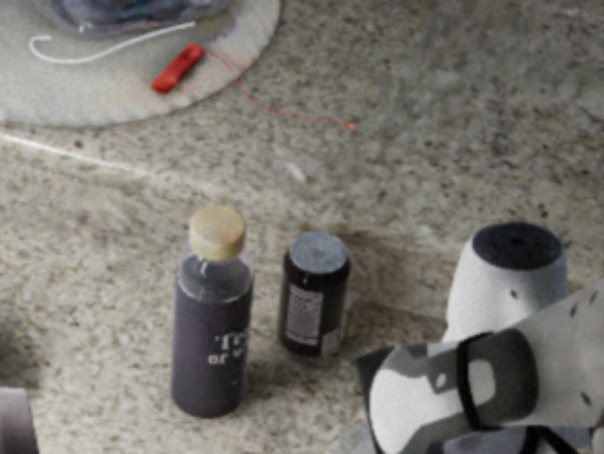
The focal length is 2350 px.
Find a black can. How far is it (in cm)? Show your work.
Location: (307, 276)
Opposite edges: (307, 357), (319, 232)
Size in the image = √((319 - 307)² + (357 - 232)²) = 126 px
Actual size ≈ 12.5 cm
Depth = focal length × actual size / size in the image = 2350 × 12.5 / 126 = 233.1 cm
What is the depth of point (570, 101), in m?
2.404
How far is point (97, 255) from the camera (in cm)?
236.9
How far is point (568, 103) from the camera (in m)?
2.401
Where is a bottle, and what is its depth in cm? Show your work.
Location: (200, 337)
Opposite edges: (172, 328), (248, 333)
Size in the image = √((248 - 172)² + (333 - 328)²) = 76 px
Actual size ≈ 7.0 cm
Depth = focal length × actual size / size in the image = 2350 × 7.0 / 76 = 216.4 cm
